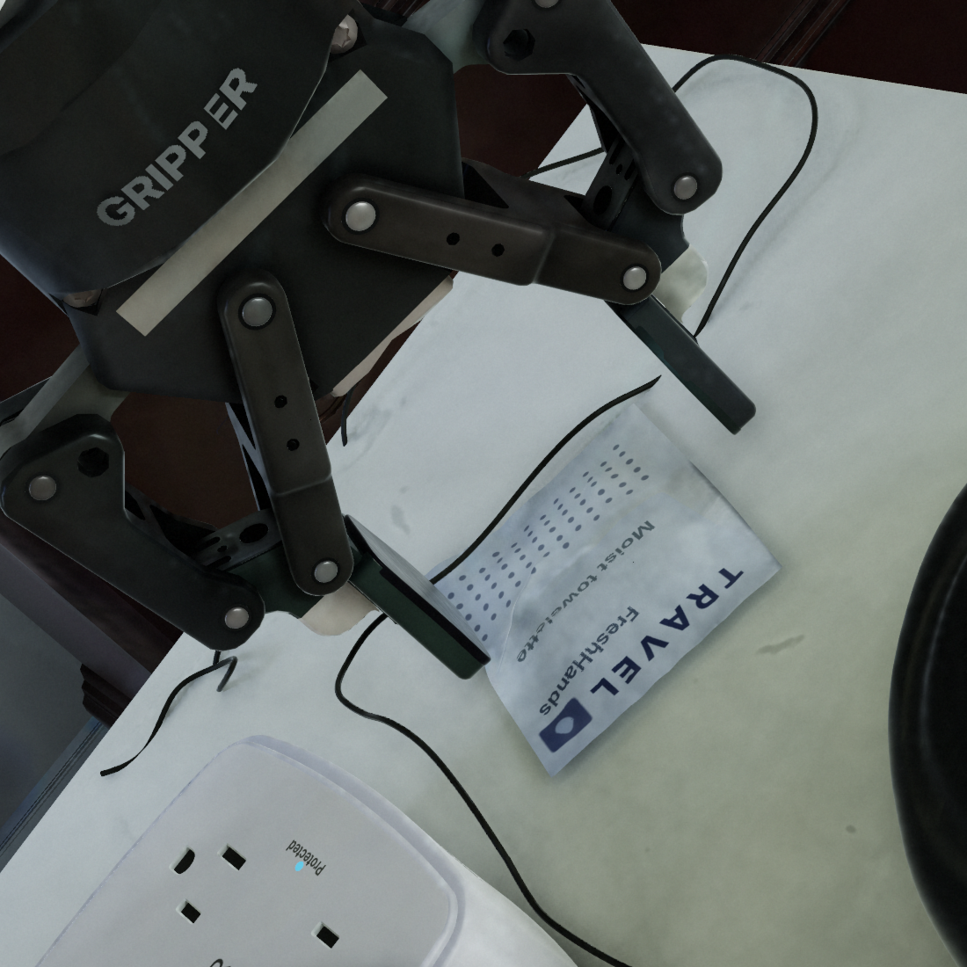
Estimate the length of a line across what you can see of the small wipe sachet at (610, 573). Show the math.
Actual size ≈ 6.0 cm
Edge pixels: (491, 683), (711, 482)
Size in pixels = √((711 - 491)² + (683 - 482)²) = 298 px
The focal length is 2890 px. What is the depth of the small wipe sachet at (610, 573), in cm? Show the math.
Depth = focal length × actual size / size in pixels = 2890 × 6.0 / 298 = 58.2 cm
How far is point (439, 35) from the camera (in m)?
0.508
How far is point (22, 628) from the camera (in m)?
1.819
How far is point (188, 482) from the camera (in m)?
1.312
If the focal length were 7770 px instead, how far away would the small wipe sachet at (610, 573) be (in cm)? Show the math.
Depth = focal length × actual size / size in pixels = 7770 × 6.0 / 298 = 156.4 cm
